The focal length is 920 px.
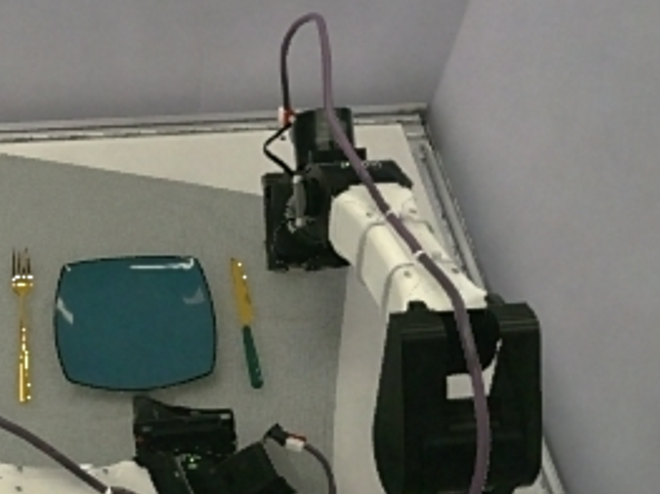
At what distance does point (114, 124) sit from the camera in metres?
1.31

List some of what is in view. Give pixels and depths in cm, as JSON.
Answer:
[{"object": "teal square plate", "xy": [129, 344], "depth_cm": 104.8}]

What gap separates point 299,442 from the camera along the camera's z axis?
0.92 m

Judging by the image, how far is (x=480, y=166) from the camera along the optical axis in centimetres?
127.9

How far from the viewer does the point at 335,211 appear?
2.442 feet

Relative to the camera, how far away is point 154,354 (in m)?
1.05

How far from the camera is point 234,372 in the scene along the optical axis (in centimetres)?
106.5

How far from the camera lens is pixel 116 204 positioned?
3.913 ft

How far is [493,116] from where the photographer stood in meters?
1.24
